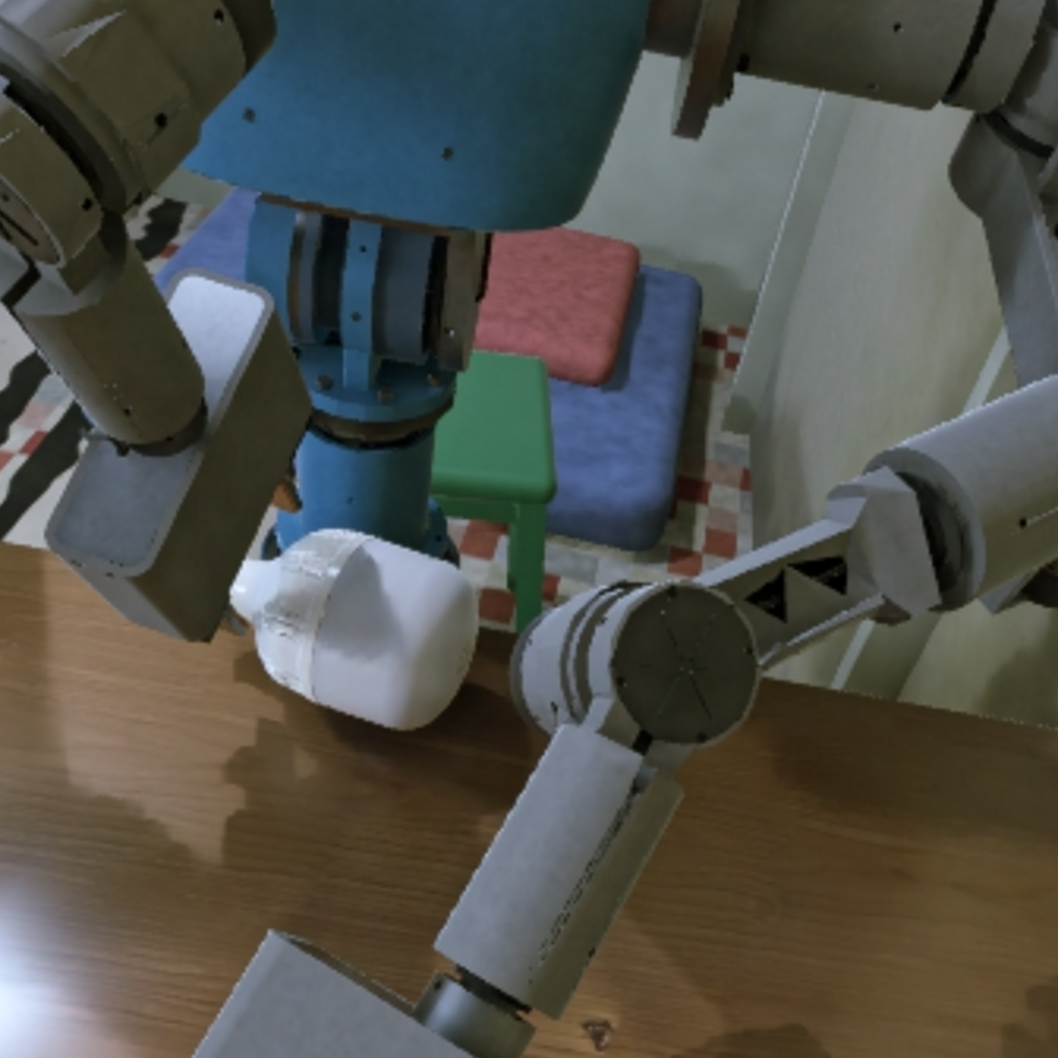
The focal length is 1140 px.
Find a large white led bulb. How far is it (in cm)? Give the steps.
Position in the image: (354, 606)
Edge pixels: (323, 705), (380, 539)
Size in the image = sqrt((380 - 323)^2 + (705 - 539)^2) = 176 px
Actual size ≈ 9.3 cm
Depth = focal length * actual size / size in the image = 1140 * 9.3 / 176 = 60.2 cm
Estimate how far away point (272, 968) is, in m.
0.350
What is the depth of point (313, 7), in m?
0.563
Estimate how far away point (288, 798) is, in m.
0.598
